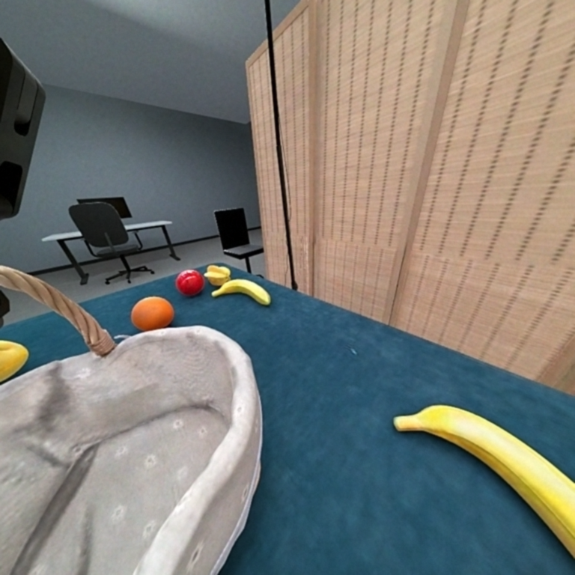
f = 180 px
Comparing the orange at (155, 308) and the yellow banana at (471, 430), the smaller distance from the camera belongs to the yellow banana.
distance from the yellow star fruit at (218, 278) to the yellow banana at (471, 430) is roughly 60.7 cm
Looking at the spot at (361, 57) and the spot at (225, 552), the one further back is the spot at (361, 57).
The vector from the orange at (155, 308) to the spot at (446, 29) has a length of 109.6 cm.
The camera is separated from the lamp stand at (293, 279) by 92.5 cm.
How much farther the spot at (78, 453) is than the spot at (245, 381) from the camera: 3.0 cm.
